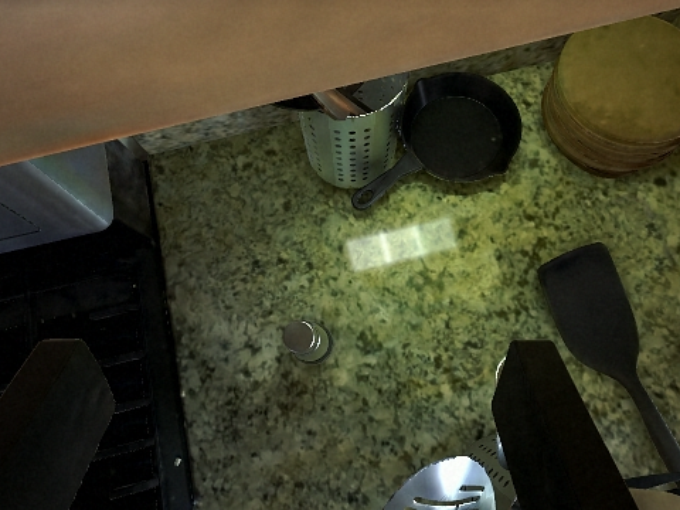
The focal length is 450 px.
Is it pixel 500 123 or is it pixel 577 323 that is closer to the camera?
pixel 577 323

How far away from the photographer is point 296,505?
1.664 ft

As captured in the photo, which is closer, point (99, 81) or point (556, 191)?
point (99, 81)

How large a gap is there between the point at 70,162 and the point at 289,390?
0.337 meters

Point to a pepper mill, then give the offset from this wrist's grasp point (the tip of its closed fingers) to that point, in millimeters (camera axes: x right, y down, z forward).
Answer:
(309, 349), offset (-21, 70, 318)

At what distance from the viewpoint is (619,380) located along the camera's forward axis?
52.1 cm

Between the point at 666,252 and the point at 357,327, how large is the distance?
40.2 centimetres

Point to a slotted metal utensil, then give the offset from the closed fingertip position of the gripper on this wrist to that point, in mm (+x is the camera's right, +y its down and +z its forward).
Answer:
[445, 480], offset (77, 131, 197)

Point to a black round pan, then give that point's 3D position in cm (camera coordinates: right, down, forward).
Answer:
[448, 132], at (14.8, -16.7, 60.8)

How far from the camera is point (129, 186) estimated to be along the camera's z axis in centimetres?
55.0

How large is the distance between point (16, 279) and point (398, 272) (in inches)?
19.52

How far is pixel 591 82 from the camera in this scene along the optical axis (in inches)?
20.97

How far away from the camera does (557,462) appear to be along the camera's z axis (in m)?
0.063

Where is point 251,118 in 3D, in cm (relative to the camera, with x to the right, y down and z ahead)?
(-11.8, -18.2, 59.4)

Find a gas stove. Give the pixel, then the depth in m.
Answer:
[30,299], 0.556 m

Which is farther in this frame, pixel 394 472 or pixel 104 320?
pixel 104 320

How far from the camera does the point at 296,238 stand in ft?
1.916

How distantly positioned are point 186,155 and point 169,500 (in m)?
0.434

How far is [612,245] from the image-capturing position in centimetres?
56.6

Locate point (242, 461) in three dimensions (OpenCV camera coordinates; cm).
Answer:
(-11.4, 24.1, 52.0)

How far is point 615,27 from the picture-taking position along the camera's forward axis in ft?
1.804

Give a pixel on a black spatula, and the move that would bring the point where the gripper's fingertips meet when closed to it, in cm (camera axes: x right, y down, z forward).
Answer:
(595, 320), offset (31.8, 6.3, 44.4)
